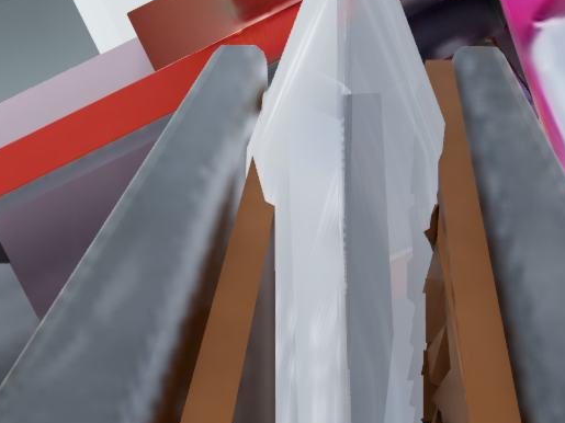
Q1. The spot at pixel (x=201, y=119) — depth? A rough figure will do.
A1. about 3 inches

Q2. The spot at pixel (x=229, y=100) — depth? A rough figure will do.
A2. about 3 inches

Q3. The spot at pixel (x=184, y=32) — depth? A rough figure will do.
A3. about 56 inches

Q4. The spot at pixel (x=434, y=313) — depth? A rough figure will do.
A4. about 2 inches

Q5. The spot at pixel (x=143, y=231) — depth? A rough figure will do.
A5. about 2 inches

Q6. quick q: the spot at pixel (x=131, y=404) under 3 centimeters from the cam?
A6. no

